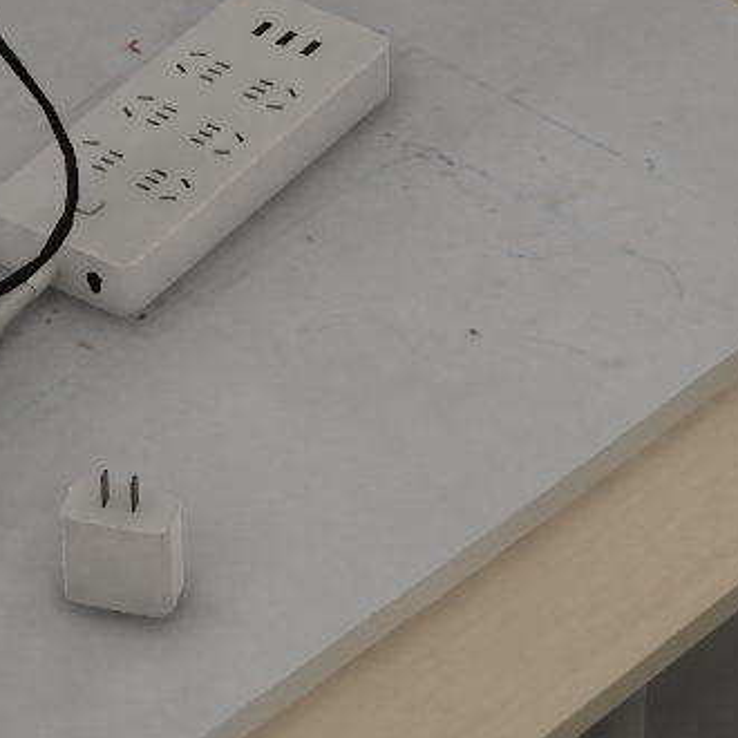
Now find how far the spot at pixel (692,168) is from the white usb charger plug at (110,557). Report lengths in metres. Straight line: 0.40 m.
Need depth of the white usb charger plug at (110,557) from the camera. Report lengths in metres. It's about 2.24 m away.
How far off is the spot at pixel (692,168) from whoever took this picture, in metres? 2.50 m or so.
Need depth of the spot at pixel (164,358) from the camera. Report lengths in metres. 2.39 m.
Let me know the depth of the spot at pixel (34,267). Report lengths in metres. The spot at pixel (34,267) sits about 2.19 m away.
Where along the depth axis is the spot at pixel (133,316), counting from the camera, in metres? Roughly 2.41 m.
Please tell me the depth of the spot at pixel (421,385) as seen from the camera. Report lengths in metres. It's roughly 2.38 m from the lens.
